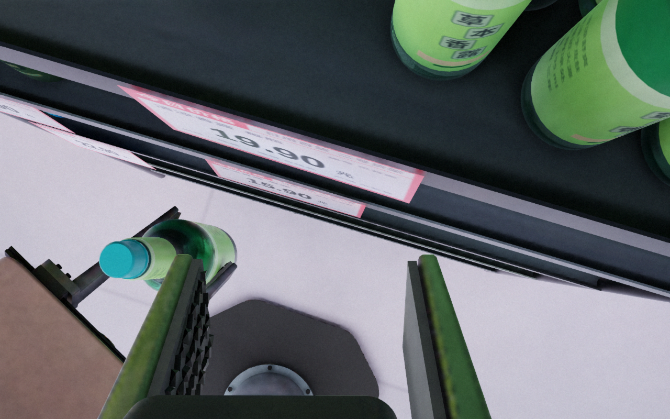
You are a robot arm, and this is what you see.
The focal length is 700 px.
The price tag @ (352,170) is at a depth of 0.35 meters.
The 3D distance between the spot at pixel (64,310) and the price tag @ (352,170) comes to 0.20 meters.
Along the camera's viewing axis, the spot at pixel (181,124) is 0.38 meters out.
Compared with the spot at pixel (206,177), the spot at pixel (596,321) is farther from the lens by 0.39 meters.
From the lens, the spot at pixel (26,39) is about 0.33 meters away.
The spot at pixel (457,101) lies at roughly 0.33 meters from the camera.
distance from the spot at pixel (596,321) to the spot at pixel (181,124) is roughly 1.42 meters
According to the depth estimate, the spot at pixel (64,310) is 0.41 meters from the camera.
